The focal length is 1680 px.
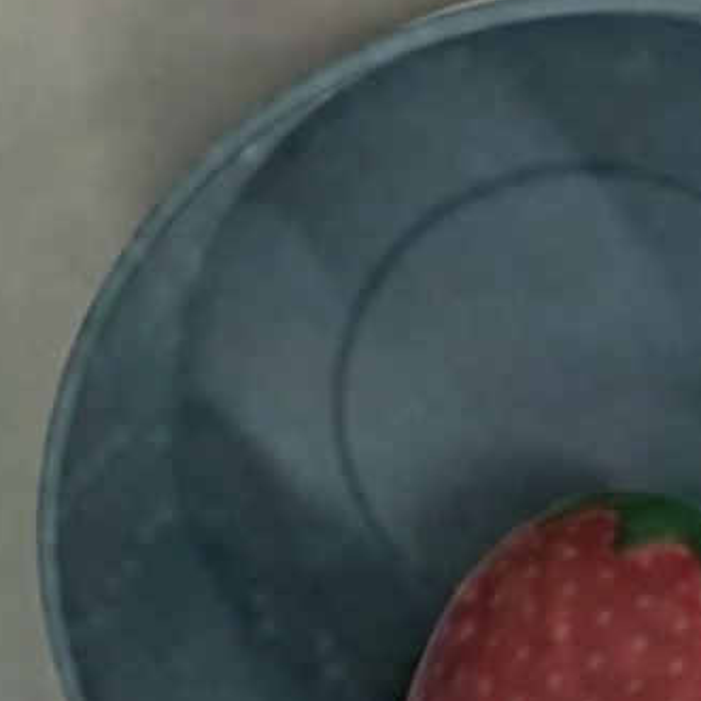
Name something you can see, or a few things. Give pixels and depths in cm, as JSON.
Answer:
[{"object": "pink strawberry", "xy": [606, 699], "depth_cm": 17.8}]

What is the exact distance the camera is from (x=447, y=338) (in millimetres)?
211

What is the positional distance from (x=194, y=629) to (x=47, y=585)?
39 millimetres

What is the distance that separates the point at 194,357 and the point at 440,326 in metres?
0.031

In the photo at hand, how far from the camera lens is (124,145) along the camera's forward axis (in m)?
0.212

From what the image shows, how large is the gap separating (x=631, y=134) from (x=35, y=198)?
7.5cm

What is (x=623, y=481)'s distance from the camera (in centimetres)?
21.4

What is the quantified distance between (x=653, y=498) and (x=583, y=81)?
0.051m

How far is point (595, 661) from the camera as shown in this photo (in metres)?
0.179

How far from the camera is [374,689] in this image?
224 millimetres

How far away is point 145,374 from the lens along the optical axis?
0.192 metres

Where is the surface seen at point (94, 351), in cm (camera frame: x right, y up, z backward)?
(-2.4, 0.0, -16.1)

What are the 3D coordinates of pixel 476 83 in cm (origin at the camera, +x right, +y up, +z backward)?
(1.5, 3.2, -20.2)

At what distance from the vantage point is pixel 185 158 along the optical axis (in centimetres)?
21.2

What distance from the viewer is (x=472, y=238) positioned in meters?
0.207
